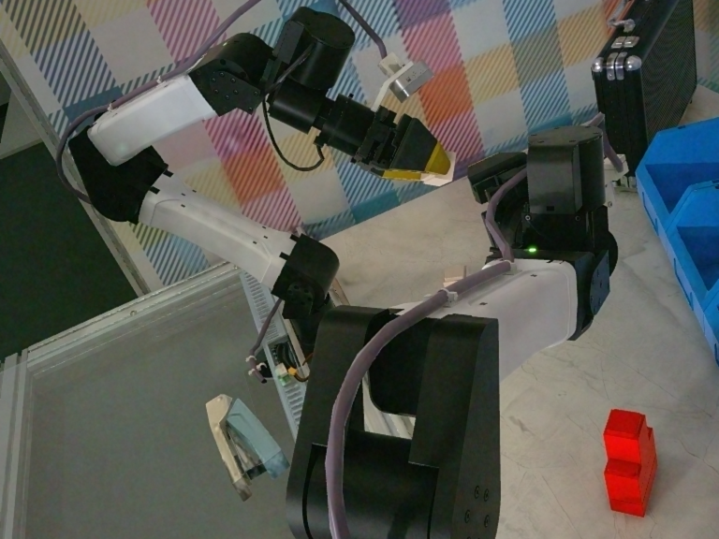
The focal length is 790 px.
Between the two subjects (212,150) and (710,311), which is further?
(212,150)

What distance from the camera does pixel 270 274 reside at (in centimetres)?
101.4

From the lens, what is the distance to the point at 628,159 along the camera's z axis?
3.697 ft

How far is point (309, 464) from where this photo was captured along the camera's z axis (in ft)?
1.284

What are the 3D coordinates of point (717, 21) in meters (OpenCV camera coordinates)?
(0.582, -0.402, 1.285)

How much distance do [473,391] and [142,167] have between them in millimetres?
752

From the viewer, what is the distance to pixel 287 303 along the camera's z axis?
1030mm

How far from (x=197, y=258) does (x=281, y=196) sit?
0.179 meters

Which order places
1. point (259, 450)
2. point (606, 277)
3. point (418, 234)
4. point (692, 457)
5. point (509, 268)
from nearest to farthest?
point (509, 268)
point (606, 277)
point (692, 457)
point (259, 450)
point (418, 234)

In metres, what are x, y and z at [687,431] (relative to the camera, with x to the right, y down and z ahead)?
(0.341, 0.169, 0.822)

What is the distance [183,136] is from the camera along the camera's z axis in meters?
1.237

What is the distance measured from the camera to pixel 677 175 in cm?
109.5

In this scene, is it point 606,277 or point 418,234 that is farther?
point 418,234

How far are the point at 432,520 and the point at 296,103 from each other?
58.1 centimetres

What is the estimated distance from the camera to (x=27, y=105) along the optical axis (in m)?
1.152

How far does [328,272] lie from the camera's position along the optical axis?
1.024 meters

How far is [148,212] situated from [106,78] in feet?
0.920
